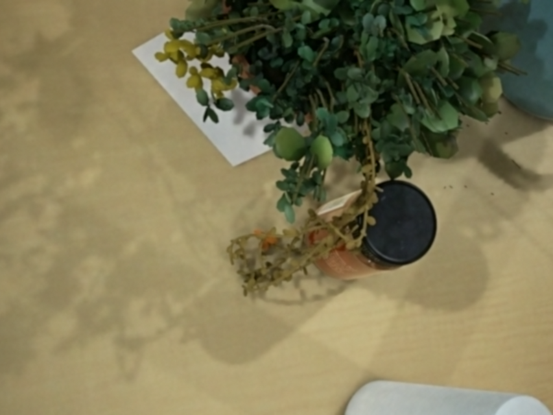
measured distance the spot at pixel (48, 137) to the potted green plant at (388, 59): 31.1 cm
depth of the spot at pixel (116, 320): 109.3 cm
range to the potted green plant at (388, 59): 98.5 cm
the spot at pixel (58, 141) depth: 109.8 cm
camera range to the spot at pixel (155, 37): 113.7 cm
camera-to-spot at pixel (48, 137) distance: 109.6 cm
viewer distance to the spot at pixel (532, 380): 121.4 cm
